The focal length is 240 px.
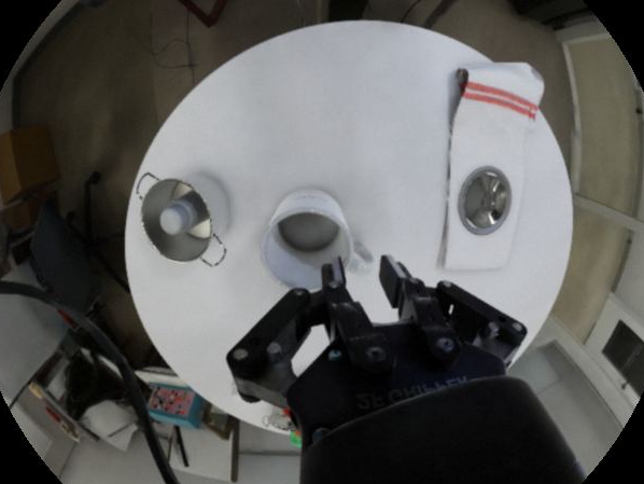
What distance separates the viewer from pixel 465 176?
27.4 centimetres

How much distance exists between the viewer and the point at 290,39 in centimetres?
21.5

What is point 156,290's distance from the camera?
33.7cm

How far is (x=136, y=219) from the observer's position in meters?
0.29

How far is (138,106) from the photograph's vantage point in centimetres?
81.6

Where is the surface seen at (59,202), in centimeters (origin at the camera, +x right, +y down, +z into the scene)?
(-177.7, -26.8, 95.1)

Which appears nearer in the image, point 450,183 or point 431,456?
point 431,456

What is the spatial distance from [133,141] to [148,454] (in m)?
1.90

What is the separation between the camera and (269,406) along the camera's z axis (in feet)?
1.51

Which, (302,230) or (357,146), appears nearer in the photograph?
(357,146)

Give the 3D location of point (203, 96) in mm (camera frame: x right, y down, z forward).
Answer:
(-145, -177, 236)

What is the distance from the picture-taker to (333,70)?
23.3 cm

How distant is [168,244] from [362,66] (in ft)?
1.03

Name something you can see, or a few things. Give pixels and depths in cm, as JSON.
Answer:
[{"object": "silver pot", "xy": [173, 247], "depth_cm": 26.0}, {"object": "office chair", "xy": [66, 248], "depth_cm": 59.6}, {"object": "white towel", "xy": [515, 90], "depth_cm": 20.5}, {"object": "big carton", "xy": [54, 169], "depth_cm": 82.9}]

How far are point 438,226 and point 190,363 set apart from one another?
1.685ft

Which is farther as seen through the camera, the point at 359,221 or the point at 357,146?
the point at 359,221

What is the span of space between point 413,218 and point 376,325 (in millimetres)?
235

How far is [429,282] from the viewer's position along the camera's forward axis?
1.123 feet
